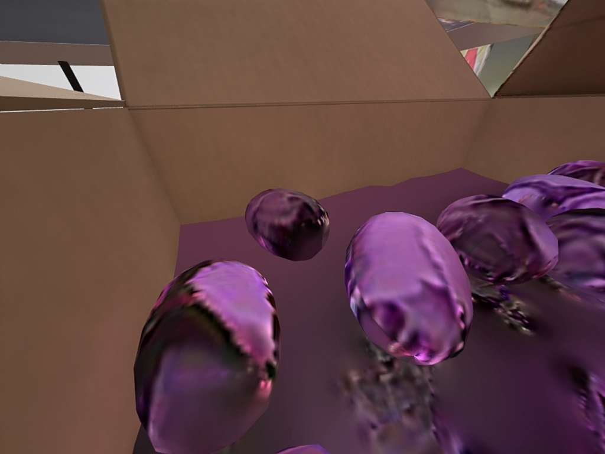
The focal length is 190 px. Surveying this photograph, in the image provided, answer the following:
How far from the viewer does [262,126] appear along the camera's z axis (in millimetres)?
116

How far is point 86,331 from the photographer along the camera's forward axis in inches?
1.61

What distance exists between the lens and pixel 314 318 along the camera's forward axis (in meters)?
0.073

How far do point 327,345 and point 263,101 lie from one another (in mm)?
127

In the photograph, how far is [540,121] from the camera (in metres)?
0.158

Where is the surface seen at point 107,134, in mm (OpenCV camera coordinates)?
(-70, -33, 68)

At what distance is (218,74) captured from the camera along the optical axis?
0.108 metres

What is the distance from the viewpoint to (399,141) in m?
0.164

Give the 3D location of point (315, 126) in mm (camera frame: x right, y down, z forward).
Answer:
(9, -69, 129)

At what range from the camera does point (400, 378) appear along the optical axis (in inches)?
2.23

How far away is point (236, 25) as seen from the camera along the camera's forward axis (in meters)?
0.121

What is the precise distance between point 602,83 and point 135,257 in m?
0.301

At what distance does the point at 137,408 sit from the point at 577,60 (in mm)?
316

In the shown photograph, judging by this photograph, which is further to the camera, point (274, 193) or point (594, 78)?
point (594, 78)

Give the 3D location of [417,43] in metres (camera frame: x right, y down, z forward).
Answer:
(0.106, -0.169, 0.173)

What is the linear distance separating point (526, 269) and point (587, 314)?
1.24 inches

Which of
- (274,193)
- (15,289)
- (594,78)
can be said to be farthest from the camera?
(594,78)

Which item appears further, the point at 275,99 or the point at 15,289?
the point at 275,99

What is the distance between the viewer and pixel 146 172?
0.306ft

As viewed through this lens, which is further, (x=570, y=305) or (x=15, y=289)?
(x=570, y=305)

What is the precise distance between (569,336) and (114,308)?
14.1 cm

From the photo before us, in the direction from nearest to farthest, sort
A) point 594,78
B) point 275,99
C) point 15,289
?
point 15,289 → point 275,99 → point 594,78
